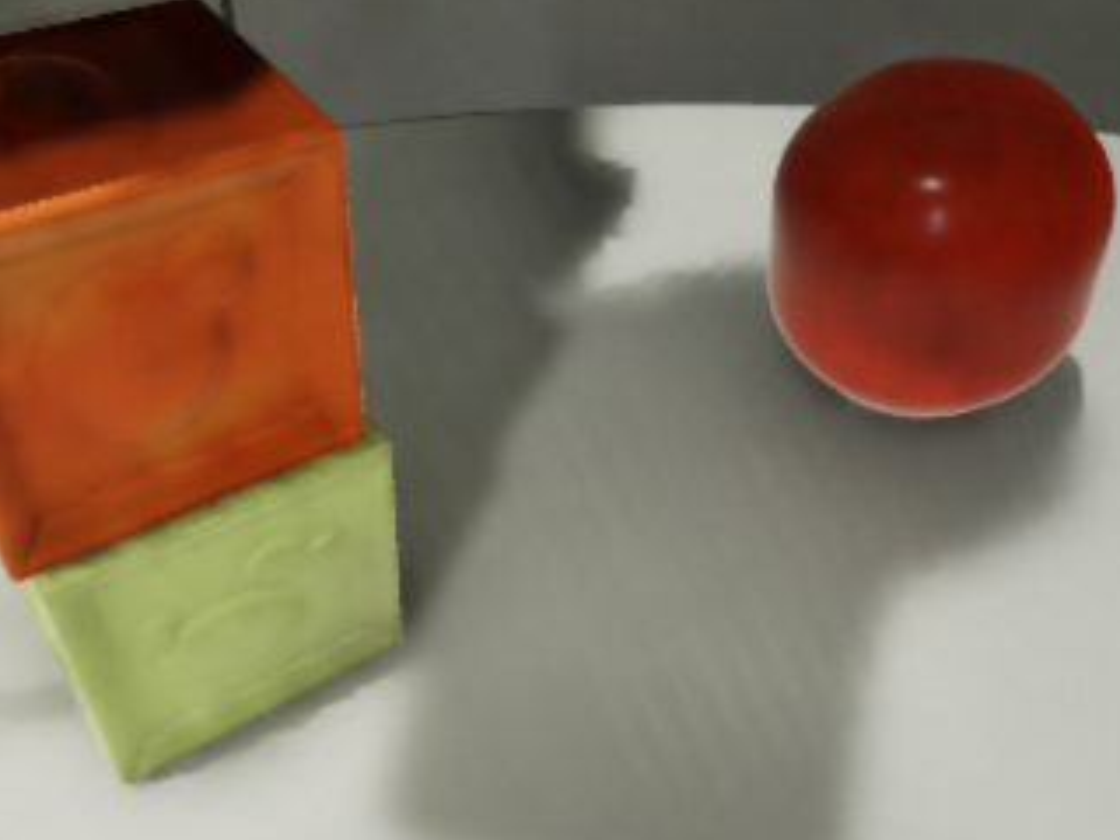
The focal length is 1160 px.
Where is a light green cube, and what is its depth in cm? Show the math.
Location: (299, 603)
Edge pixels: (66, 685), (395, 521)
Apparent span = √((395 − 66)² + (685 − 521)²) = 368 px
Physical span ≈ 6.5 cm
Depth = focal length × physical span ÷ apparent span = 1160 × 6.5 ÷ 368 = 20.5 cm
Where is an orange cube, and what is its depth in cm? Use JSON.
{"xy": [89, 250], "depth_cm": 13.5}
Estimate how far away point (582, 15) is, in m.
1.068
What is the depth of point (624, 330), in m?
0.292
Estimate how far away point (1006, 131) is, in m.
0.230
